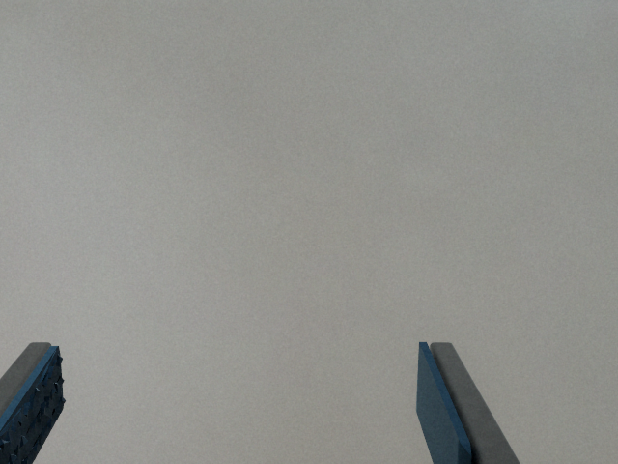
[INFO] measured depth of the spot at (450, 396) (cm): 18.8
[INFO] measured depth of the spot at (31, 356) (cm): 20.3
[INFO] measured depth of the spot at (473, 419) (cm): 17.5
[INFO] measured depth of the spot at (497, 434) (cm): 16.8
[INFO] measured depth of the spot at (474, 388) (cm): 18.9
